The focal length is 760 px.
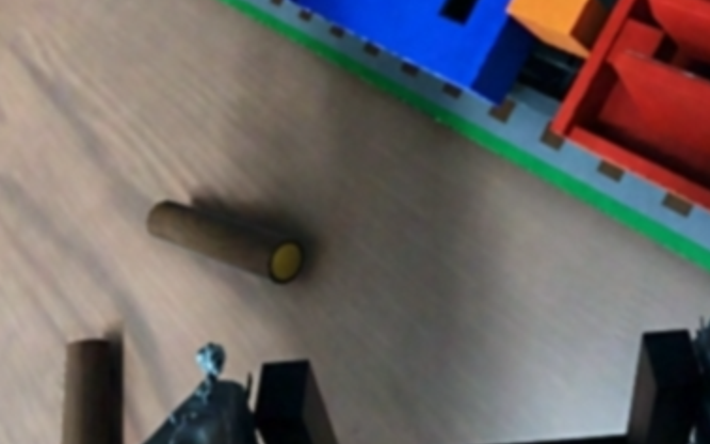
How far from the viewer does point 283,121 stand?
0.34 metres

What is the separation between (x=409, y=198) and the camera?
0.28 metres

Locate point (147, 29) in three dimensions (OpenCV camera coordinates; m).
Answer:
(-0.111, -0.107, 0.430)

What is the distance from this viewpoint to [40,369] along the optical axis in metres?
0.42

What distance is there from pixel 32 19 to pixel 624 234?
0.44m

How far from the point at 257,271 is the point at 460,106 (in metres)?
0.10

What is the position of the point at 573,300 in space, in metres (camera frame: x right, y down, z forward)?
(0.068, 0.024, 0.231)

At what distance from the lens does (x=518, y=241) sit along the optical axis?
0.25m

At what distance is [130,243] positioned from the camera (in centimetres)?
39.4

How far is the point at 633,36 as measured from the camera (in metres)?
0.18

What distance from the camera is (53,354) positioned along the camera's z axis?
415mm

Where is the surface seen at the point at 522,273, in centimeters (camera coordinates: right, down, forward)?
(5.5, 1.7, 24.5)

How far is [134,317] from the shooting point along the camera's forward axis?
0.38 meters

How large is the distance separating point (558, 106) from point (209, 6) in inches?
9.00

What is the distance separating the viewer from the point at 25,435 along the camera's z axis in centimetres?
41.5
